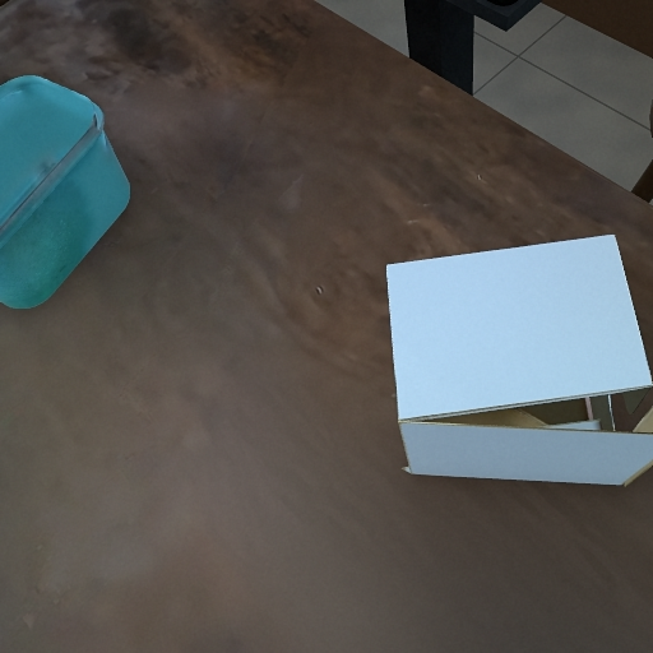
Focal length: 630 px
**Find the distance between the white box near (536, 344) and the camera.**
0.232 metres

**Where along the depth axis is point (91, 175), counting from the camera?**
0.393 metres

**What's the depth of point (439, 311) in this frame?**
0.246 metres

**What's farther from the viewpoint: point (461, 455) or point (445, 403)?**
point (461, 455)

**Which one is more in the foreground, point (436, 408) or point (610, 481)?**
point (436, 408)

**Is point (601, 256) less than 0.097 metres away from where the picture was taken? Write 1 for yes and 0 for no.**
0

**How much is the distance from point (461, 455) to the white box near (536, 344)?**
0.065 metres

